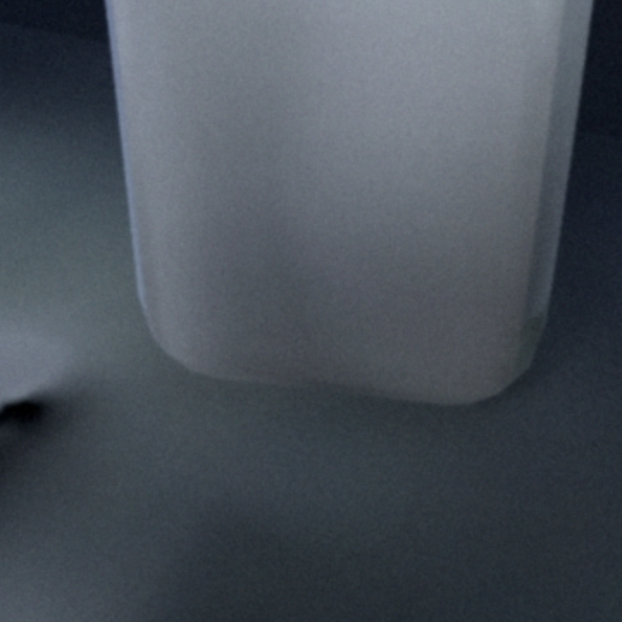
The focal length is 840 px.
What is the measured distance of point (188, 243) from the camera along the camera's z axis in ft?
0.53

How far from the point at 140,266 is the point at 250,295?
2.6 centimetres

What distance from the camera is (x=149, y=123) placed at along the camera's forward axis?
0.493 ft

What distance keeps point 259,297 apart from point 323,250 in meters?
0.02

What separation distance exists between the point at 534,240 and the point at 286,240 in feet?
0.15

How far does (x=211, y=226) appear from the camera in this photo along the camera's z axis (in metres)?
0.16

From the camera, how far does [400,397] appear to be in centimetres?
17.6

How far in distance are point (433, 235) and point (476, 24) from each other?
0.126 ft

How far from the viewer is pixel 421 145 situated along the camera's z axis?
0.14 meters

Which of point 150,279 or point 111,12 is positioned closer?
point 111,12

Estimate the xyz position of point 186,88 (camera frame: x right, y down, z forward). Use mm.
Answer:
(-21, -38, 143)

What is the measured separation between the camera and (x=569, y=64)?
5.33 inches

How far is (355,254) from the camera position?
15.4 cm

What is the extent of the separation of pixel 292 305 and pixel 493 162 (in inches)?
1.90

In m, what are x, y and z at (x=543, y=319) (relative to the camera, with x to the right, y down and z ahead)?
(0.048, 0.002, 0.170)

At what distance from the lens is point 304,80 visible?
0.14 m

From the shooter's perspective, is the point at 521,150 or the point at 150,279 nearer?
the point at 521,150

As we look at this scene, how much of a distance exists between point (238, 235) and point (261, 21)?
40 millimetres

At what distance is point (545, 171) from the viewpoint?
14.4 cm

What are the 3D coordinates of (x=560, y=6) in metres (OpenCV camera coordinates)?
(0.040, -0.049, 0.127)
